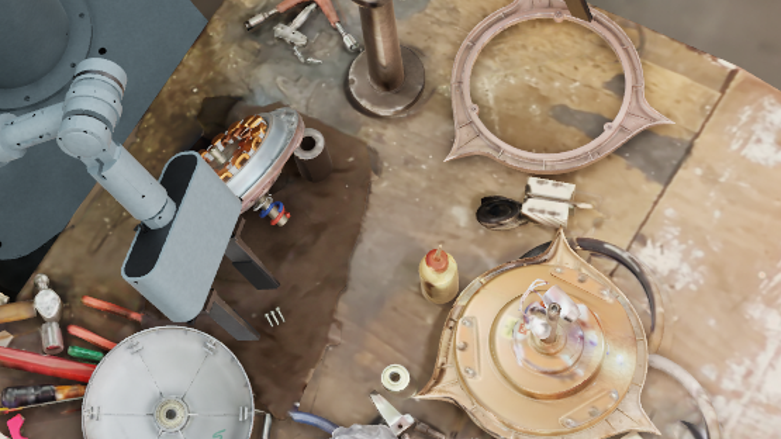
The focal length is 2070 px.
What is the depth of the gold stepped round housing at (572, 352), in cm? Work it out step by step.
Actual span: about 24.1 cm
Edge pixels: (457, 297), (642, 385)
Apparent span = sqrt((642 - 457)^2 + (385 - 297)^2) = 205 px
Depth = focal length * actual span / apparent span = 2070 * 24.1 / 205 = 243.4 cm
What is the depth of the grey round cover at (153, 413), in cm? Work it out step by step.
Actual span: about 20.3 cm
Edge pixels: (81, 413), (254, 413)
Apparent span = 254 - 81 = 173 px
Depth = focal length * actual span / apparent span = 2070 * 20.3 / 173 = 242.9 cm
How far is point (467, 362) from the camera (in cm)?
237.1
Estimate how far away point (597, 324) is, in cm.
239.1
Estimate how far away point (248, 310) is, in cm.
246.2
